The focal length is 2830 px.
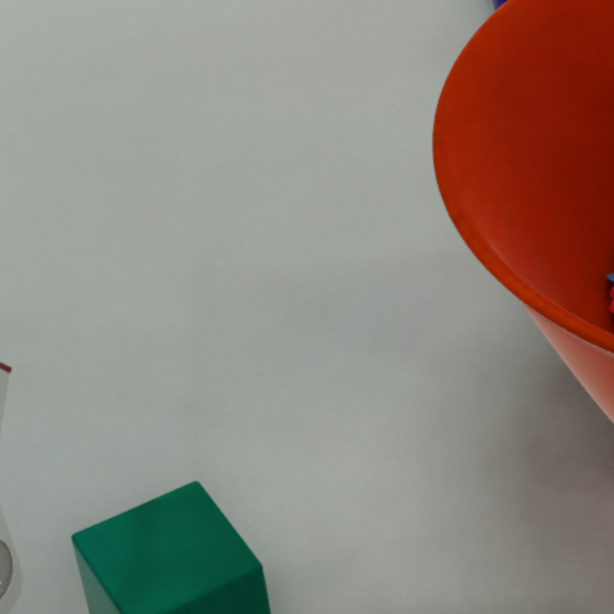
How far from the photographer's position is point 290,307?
66.5 cm

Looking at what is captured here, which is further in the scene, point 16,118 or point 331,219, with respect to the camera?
point 16,118

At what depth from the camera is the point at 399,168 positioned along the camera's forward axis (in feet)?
2.30

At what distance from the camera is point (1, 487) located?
627 mm

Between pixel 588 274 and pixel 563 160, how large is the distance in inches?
1.04

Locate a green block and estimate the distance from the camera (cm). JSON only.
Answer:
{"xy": [163, 562], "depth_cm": 56.0}

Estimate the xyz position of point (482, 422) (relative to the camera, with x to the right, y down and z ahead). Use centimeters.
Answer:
(3.9, 2.6, 62.6)

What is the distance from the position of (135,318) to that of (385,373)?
65 mm

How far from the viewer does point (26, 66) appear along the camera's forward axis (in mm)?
755

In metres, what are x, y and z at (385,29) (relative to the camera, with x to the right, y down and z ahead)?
(0.021, -0.073, 0.750)

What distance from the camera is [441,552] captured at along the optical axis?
0.60m

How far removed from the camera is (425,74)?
28.84 inches

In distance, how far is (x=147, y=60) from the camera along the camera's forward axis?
75.1 centimetres

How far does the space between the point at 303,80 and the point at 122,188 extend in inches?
2.38

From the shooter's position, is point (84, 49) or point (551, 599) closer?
point (551, 599)

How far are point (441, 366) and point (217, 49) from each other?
147 millimetres

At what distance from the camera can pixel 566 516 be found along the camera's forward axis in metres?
0.60

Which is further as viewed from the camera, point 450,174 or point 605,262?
point 605,262
